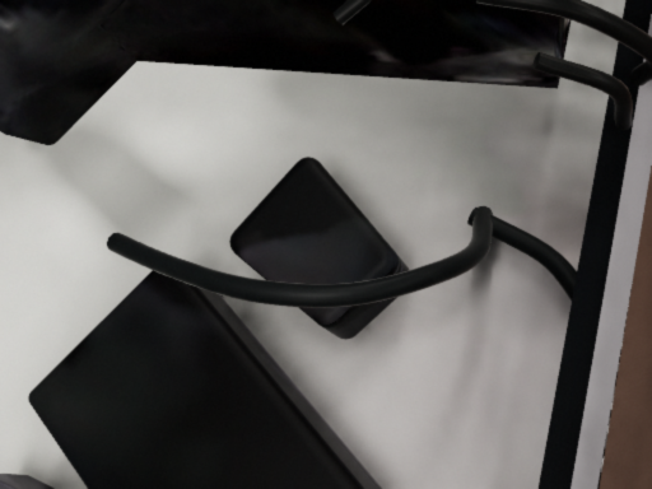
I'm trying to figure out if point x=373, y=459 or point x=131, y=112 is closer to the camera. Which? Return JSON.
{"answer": "point x=373, y=459"}
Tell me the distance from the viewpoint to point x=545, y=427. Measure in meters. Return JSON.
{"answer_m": 0.281}
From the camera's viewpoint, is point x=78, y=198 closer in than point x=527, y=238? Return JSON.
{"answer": false}
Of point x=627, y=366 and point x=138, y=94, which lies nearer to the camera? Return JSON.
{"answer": "point x=627, y=366"}
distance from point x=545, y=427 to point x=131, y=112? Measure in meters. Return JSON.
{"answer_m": 0.242}
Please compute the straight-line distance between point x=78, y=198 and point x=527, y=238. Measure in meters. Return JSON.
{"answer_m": 0.215}
